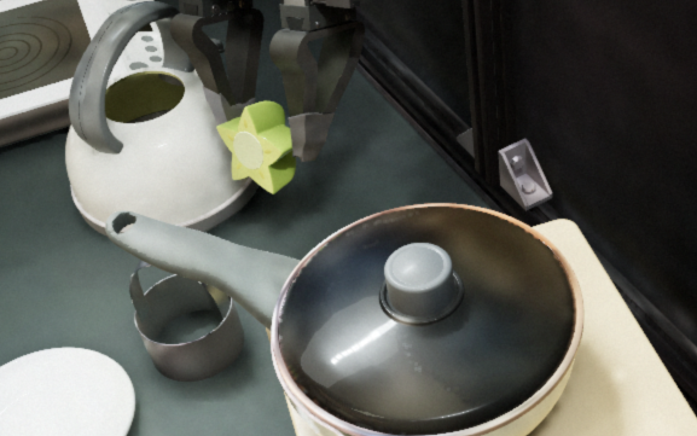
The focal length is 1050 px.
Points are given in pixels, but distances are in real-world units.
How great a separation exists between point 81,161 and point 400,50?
0.242 meters

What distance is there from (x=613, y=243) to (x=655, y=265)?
0.150 ft

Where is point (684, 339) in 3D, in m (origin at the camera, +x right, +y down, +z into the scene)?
(0.175, 0.064, 0.534)

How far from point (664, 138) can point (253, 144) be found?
0.227m

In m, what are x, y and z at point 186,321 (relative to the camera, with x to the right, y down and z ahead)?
(-0.094, 0.061, 0.622)

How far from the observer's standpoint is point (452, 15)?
2.121ft

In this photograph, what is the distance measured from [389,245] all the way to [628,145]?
166mm

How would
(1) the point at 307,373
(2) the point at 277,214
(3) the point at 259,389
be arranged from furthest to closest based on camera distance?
1. (2) the point at 277,214
2. (3) the point at 259,389
3. (1) the point at 307,373

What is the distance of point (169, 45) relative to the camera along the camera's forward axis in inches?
26.96

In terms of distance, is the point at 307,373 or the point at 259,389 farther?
the point at 259,389

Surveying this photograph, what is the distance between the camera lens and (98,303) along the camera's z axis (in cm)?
64.3

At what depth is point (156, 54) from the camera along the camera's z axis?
2.552 feet

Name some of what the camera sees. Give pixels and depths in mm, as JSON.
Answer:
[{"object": "white round plate", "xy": [62, 395], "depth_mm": 591}, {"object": "dark grey cylinder", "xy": [193, 296], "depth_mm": 618}, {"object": "cookware", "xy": [428, 349], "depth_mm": 377}]

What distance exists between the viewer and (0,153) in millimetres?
763

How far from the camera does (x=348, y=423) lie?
1.215 ft

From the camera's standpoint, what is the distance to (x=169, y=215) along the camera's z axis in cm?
65.7

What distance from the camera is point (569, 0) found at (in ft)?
1.686
